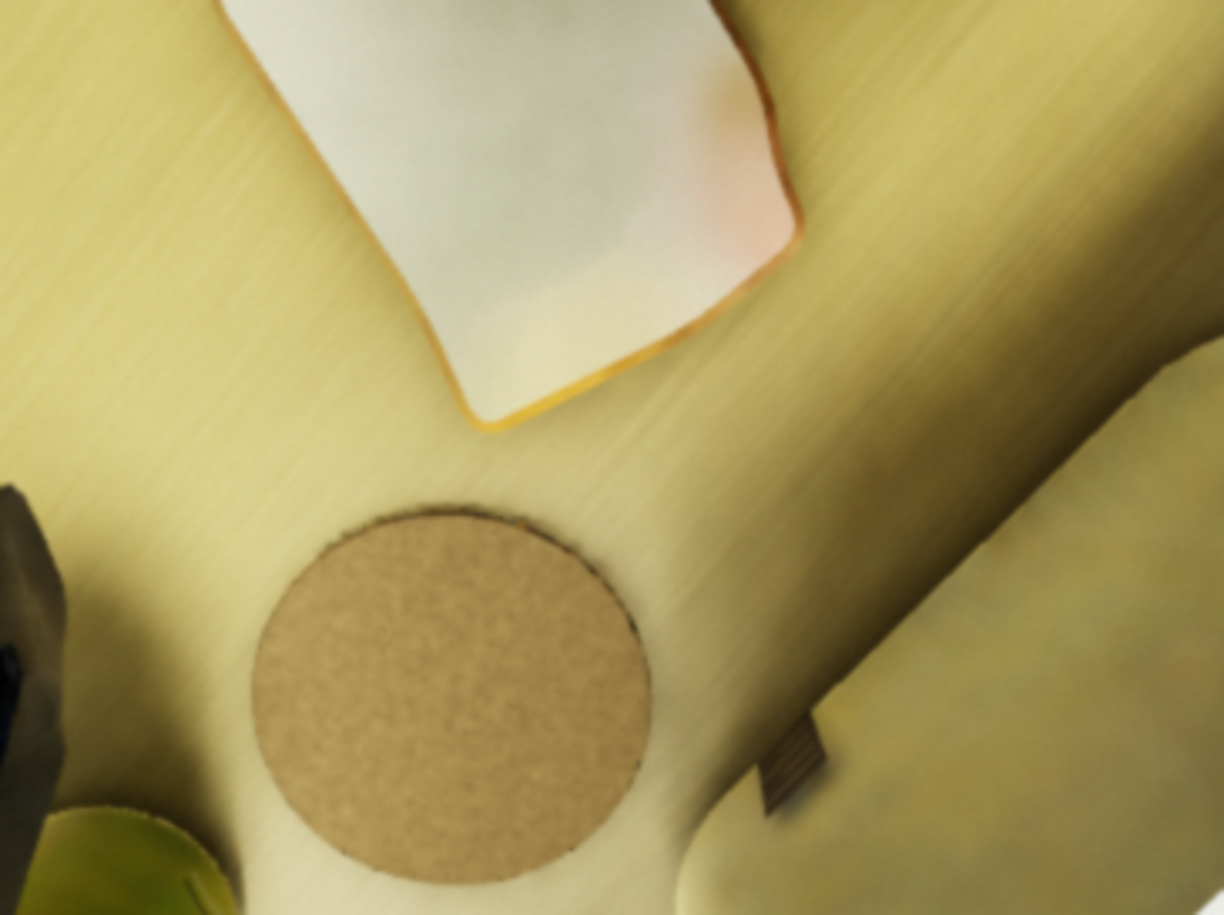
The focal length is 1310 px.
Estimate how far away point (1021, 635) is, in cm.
27.4
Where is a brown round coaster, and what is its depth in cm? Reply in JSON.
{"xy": [457, 739], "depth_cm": 33.8}
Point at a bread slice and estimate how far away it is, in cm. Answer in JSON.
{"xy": [528, 256], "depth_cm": 30.2}
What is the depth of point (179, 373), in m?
0.323
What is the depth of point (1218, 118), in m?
0.325
